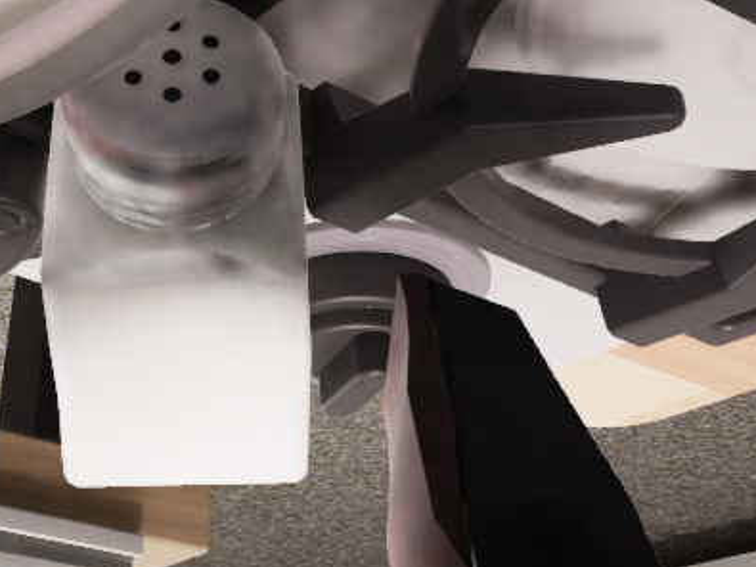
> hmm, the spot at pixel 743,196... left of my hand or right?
right
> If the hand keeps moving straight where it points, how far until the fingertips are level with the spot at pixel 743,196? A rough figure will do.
approximately 2 inches
